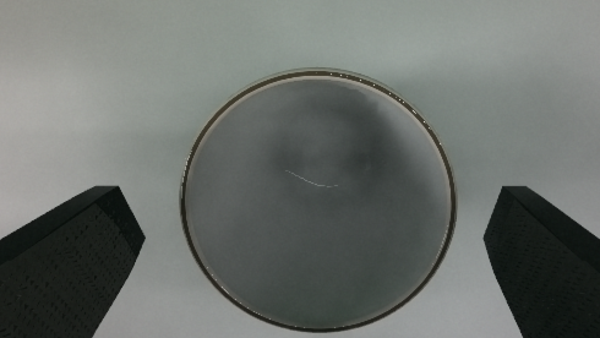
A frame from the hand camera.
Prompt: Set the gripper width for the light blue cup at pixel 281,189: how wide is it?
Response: about 7.2 centimetres

